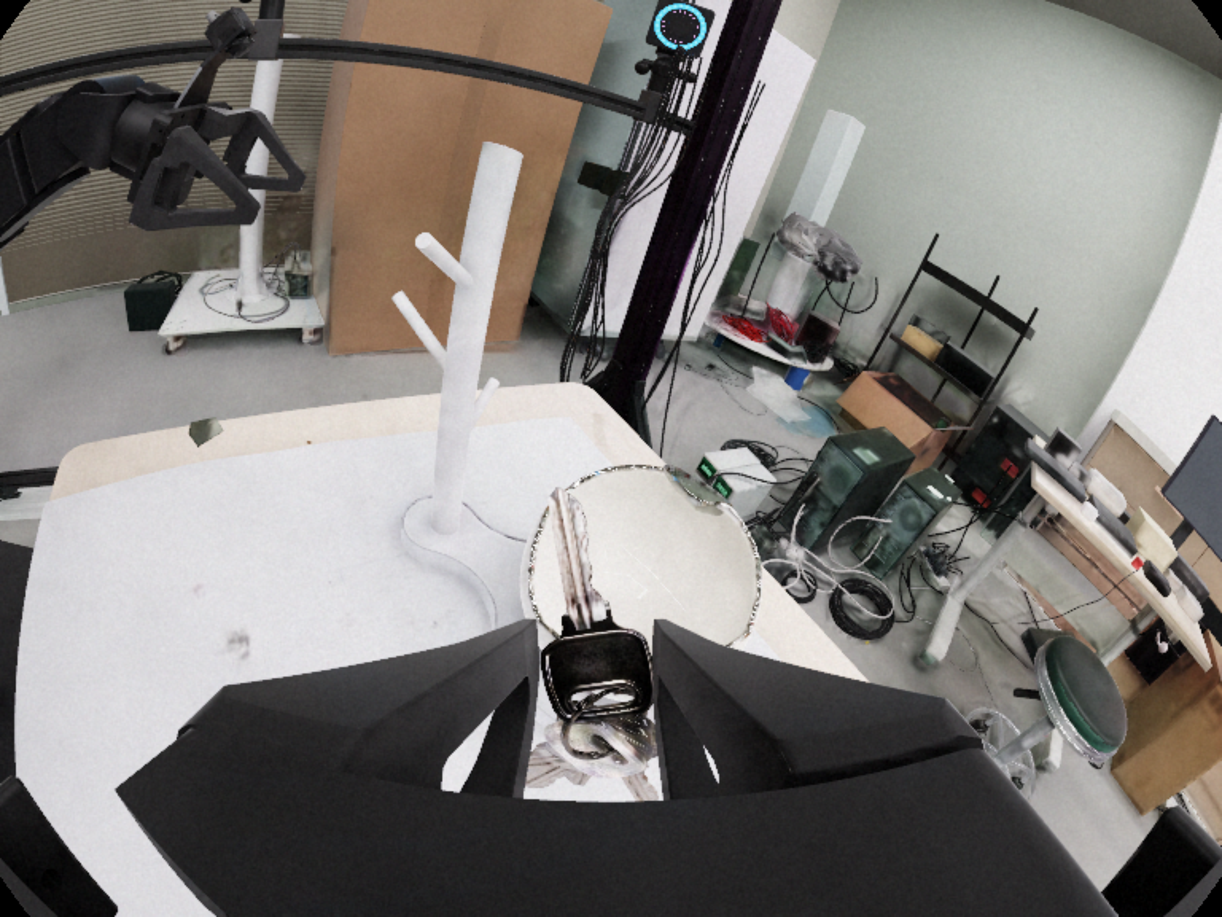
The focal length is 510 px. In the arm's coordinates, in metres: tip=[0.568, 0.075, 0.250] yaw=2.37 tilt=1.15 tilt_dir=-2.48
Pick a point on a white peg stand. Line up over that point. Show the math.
White peg stand: pixel (460, 535)
Spot straight below the gripper: (501, 816)
Offset right in the picture ≈ -0.053 m
Offset up in the picture ≈ 0.178 m
Picture right, in the arm's axes = (cos(yaw), sin(yaw)) = (cos(2.37), sin(2.37)) = (-0.717, 0.697)
Picture up, in the arm's axes = (-sin(yaw), cos(yaw)) = (-0.697, -0.717)
Move = offset right × picture right + offset up × picture up = -0.053 × (-0.717, 0.697) + 0.178 × (-0.697, -0.717) = (-0.086, -0.165) m
Target = tip + move = (0.568, 0.075) + (-0.086, -0.165) = (0.482, -0.090) m
Length of the move = √((-0.086)² + (-0.165)²) = 0.186 m
Lined up to begin with (within 0.02 m)? 0.186 ≥ 0.02, so no
